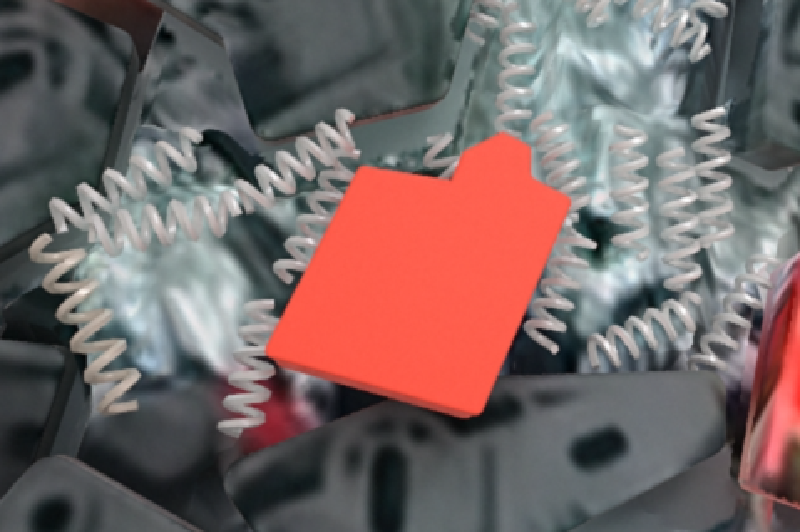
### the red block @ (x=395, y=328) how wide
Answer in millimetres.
~29 mm.

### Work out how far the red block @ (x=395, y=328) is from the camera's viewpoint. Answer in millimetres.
~122 mm.

